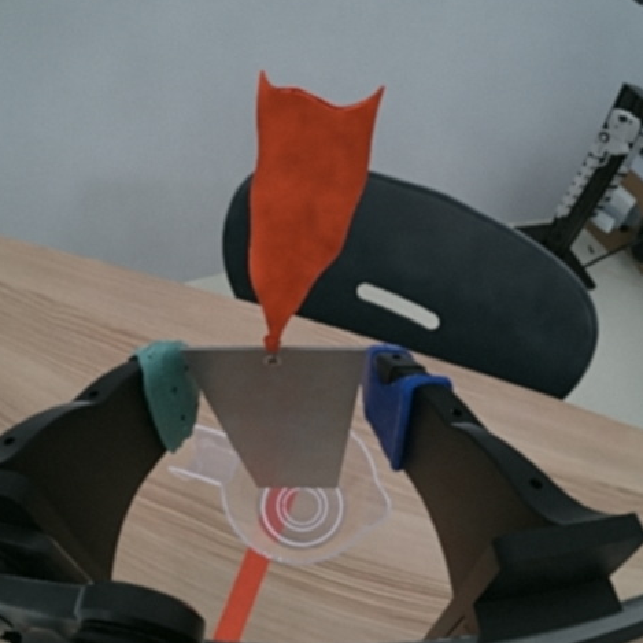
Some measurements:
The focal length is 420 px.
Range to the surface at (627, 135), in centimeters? approximately 83.8 centimeters
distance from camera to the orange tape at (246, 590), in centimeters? approximately 26.7 centimeters
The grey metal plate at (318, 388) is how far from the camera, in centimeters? approximately 11.0 centimeters
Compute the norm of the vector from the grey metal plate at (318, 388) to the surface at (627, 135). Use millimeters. approximately 1196 millimeters
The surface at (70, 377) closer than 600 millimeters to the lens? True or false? true
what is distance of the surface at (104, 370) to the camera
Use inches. approximately 14.4 inches
